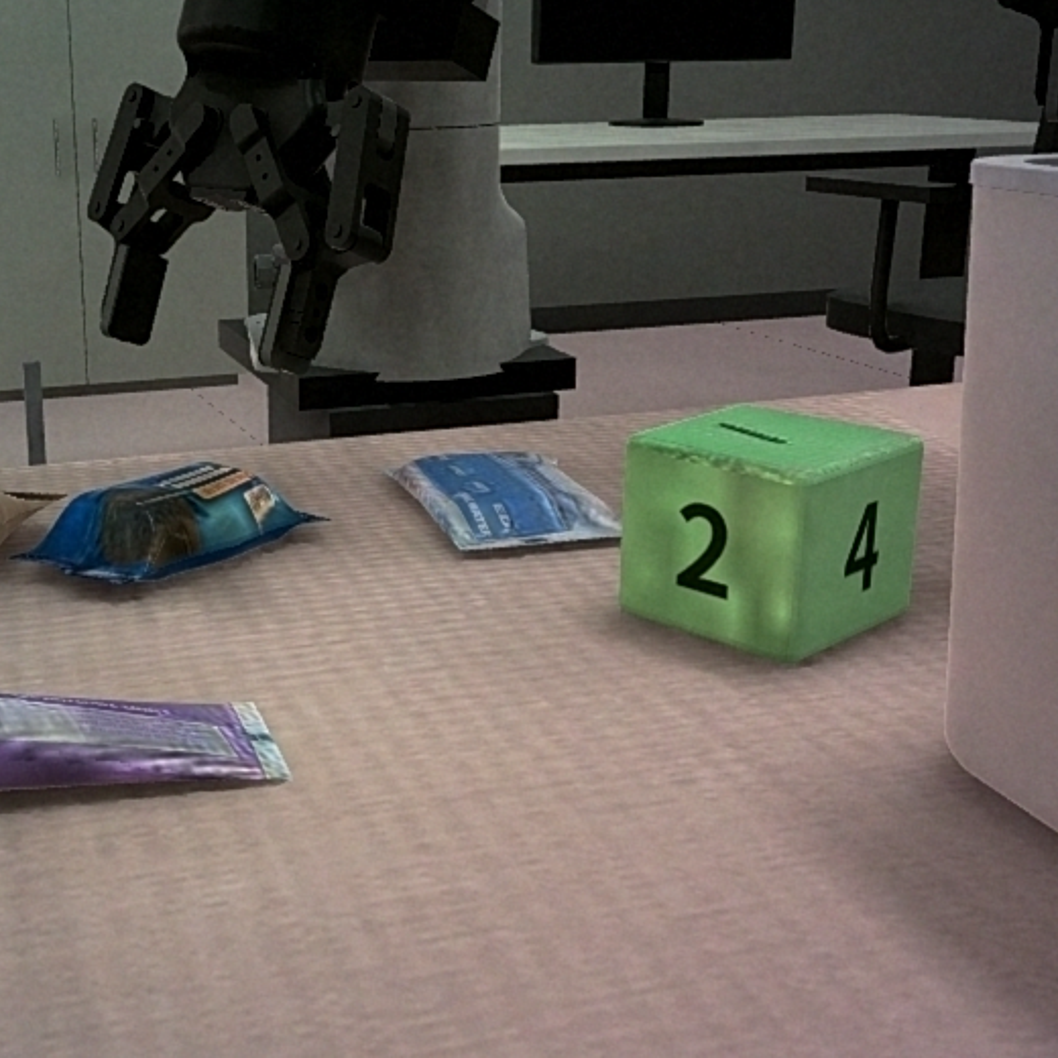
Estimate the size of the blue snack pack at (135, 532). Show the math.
Actual size ~ 10.6 cm
Endpoints: (27, 561), (278, 495)
Apparent size = sqrt((278 - 27)**2 + (561 - 495)**2) = 260 px
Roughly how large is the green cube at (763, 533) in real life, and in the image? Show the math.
Actual size ~ 10.0 cm
Endpoints: (622, 520), (913, 548)
Apparent size = sqrt((913 - 622)**2 + (548 - 520)**2) = 292 px
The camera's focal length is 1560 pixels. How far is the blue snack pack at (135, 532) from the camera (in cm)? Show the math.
Depth = focal length * actual size / apparent size = 1560 * 10.6 / 260 = 63.6 cm
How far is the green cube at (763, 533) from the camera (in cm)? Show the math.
Depth = focal length * actual size / apparent size = 1560 * 10.0 / 292 = 53.4 cm
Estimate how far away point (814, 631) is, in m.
0.507
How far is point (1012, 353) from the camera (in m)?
0.386
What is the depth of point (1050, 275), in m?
0.370
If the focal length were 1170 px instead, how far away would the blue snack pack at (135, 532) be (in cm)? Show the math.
Depth = focal length * actual size / apparent size = 1170 * 10.6 / 260 = 47.7 cm
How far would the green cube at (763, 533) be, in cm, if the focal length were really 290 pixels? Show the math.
Depth = focal length * actual size / apparent size = 290 * 10.0 / 292 = 9.9 cm
